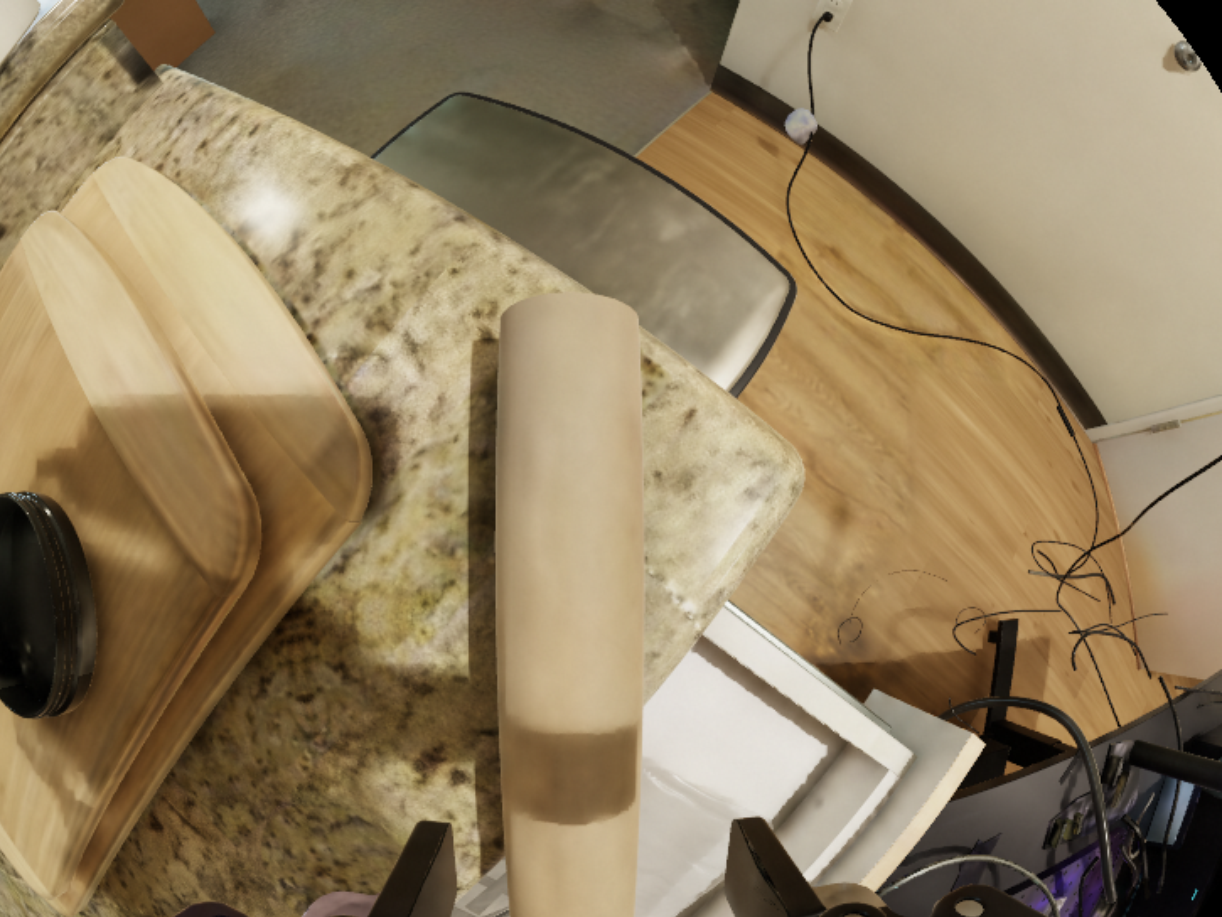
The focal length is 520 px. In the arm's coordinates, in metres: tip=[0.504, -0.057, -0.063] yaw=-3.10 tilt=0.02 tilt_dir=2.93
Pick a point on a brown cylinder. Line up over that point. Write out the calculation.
Brown cylinder: at (575, 466)
Going straight down, the gripper lands at: (586, 786)
Error right in the image ≈ -0.003 m
Error up in the image ≈ 0.090 m
Image right, in the arm's axes = (cos(yaw), sin(yaw)) = (cos(-3.10), sin(-3.10)) = (-0.999, -0.042)
Image up, in the arm's axes = (-sin(yaw), cos(yaw)) = (0.042, -0.999)
Move = error right × image right + error up × image up = -0.003 × (-0.999, -0.042) + 0.090 × (0.042, -0.999) = (0.007, -0.090) m
New position = tip + move = (0.504, -0.057) + (0.007, -0.090) = (0.511, -0.147) m
Length of the move = √(0.007² + (-0.090)²) = 0.090 m
Lined up before moving (within 0.02 m)? 0.090 ≥ 0.02, so no
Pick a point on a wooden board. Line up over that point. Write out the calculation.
Wooden board: at (128, 209)
Going straight down, the gripper lands at: (586, 786)
Error right in the image ≈ -0.241 m
Error up in the image ≈ 0.237 m
Image right, in the arm's axes = (cos(yaw), sin(yaw)) = (cos(-3.10), sin(-3.10)) = (-0.999, -0.042)
Image up, in the arm's axes = (-sin(yaw), cos(yaw)) = (0.042, -0.999)
Move = error right × image right + error up × image up = -0.241 × (-0.999, -0.042) + 0.237 × (0.042, -0.999) = (0.251, -0.227) m
New position = tip + move = (0.504, -0.057) + (0.251, -0.227) = (0.755, -0.284) m
Length of the move = √(0.251² + (-0.227)²) = 0.338 m
Lined up before moving (within 0.02 m)? 0.338 ≥ 0.02, so no
